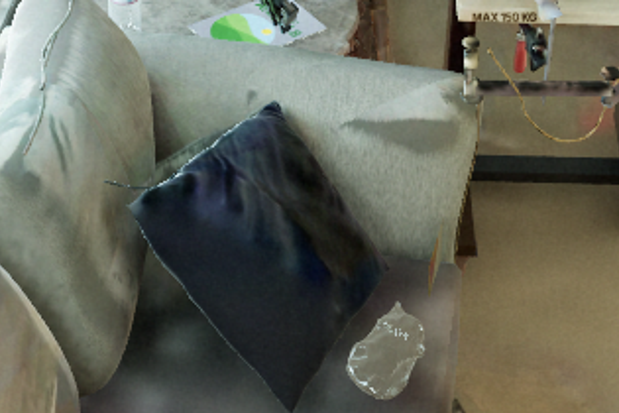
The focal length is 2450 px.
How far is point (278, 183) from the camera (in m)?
4.33
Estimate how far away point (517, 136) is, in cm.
557.3
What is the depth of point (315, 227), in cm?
433.1
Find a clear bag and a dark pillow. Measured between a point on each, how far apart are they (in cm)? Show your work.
Clear bag: at (392, 362), depth ≈ 427.1 cm
Dark pillow: at (276, 229), depth ≈ 425.5 cm
Offset in the image plane ≈ 30.8 cm
Depth offset = 427.1 − 425.5 = 1.6 cm
Distance = √(offset in the image plane² + depth offset²) = √(30.8² + 1.6²) = 30.8 cm
